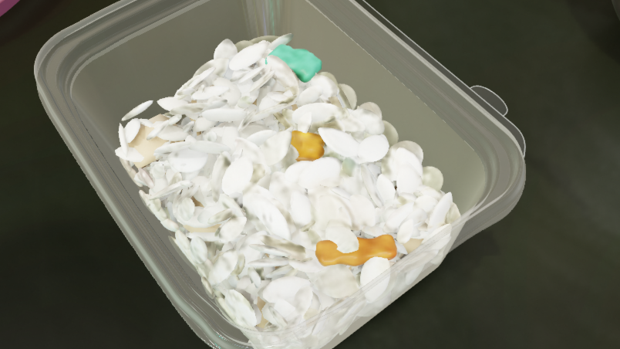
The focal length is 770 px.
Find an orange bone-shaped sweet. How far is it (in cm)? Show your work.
Pixel: (370, 247)
Edge pixels: (315, 255), (397, 247)
Apparent size = √((397 - 315)² + (255 - 247)²) = 82 px
True size ≈ 3.2 cm
Depth = focal length · true size / apparent size = 770 · 3.2 / 82 = 30.0 cm
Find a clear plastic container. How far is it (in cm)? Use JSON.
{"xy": [125, 51], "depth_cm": 34.7}
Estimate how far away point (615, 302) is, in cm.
31.2
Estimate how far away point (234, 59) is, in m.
0.373
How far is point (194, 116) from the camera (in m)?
0.364
